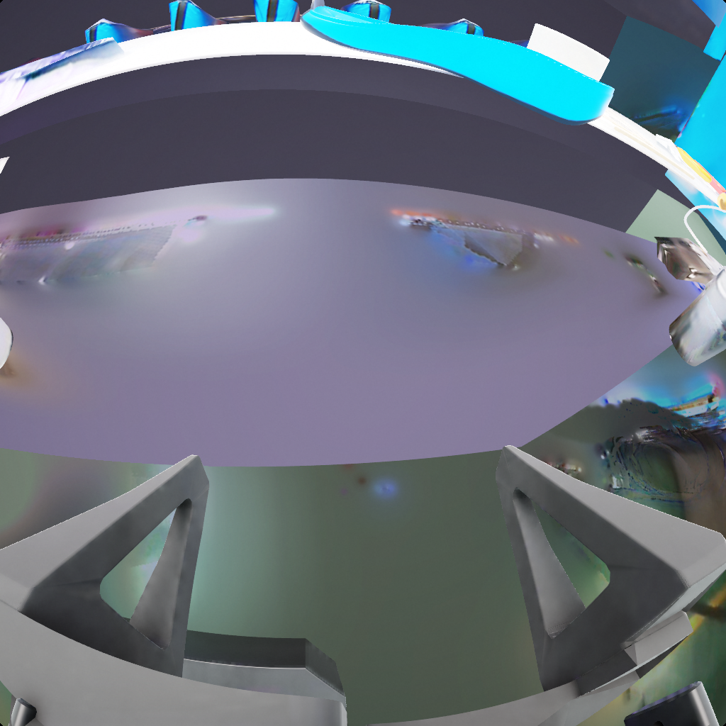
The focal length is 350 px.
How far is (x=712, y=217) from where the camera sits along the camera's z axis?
13.86 inches

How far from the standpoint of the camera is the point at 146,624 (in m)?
0.068

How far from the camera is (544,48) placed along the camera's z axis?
0.748 ft

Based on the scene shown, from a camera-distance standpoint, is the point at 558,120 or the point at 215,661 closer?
the point at 558,120

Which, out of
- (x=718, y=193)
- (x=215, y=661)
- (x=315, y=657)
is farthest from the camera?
(x=315, y=657)

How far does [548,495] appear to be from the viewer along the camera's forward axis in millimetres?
78

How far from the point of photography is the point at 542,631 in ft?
0.230

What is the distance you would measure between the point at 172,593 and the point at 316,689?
1.843 feet

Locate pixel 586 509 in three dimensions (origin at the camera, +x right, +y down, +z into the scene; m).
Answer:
(0.049, 0.032, 0.062)

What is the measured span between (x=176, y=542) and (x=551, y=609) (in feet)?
0.367

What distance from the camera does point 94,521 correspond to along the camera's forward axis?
0.183 ft

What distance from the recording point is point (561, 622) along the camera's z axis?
0.069 m

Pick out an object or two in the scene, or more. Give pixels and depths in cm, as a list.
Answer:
- blue shoe sole (556, 87): 14.3 cm

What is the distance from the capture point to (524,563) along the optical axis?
3.39 inches

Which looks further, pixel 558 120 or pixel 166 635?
pixel 558 120

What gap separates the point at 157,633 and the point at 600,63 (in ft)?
1.698

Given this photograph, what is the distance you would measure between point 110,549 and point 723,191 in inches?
27.89

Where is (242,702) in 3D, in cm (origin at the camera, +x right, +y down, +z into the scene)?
(-1.4, 3.9, 2.6)
